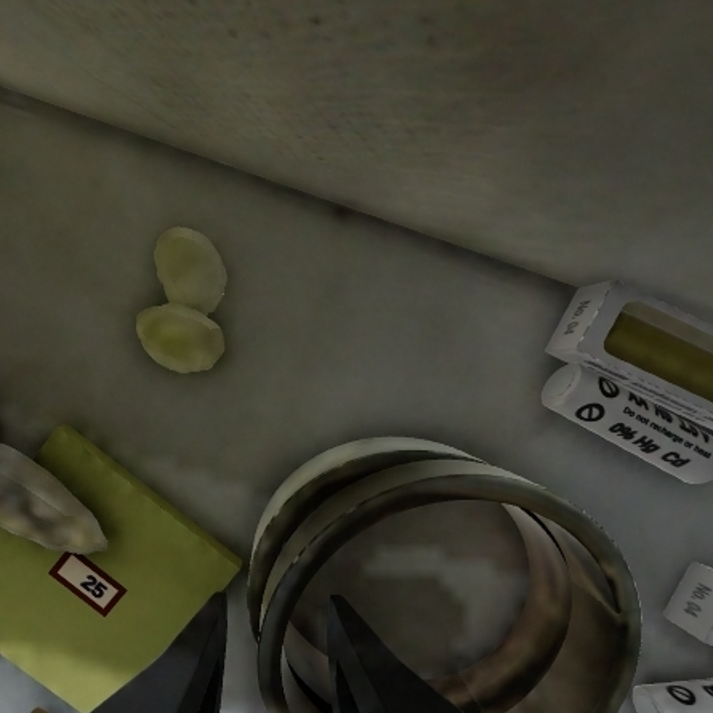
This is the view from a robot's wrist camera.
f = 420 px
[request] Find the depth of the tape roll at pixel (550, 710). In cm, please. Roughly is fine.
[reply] 11 centimeters.
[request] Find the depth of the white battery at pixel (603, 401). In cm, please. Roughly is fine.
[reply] 13 centimeters.
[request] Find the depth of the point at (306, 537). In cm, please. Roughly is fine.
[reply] 9 centimeters.
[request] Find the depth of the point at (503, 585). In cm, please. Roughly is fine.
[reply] 14 centimeters.
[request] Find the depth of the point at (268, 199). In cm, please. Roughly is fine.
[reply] 13 centimeters.
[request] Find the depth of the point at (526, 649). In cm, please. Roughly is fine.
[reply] 13 centimeters.
